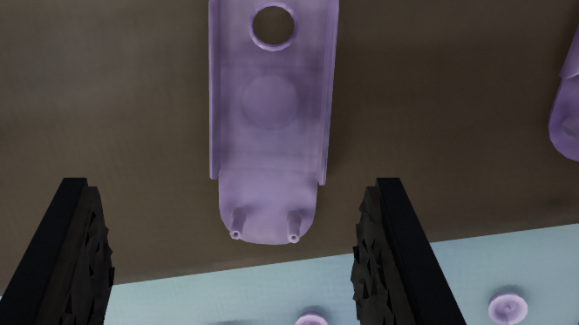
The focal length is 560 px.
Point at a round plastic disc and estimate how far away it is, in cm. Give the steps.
Pixel: (502, 301)
Edge pixels: (487, 308), (527, 308)
Span in pixels = 527 - 487 = 40 px
Real span: about 1.2 cm
Depth = focal length * real span / span in pixels = 560 * 1.2 / 40 = 16.8 cm
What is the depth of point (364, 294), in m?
0.098
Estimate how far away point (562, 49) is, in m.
0.139
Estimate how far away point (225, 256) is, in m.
0.170
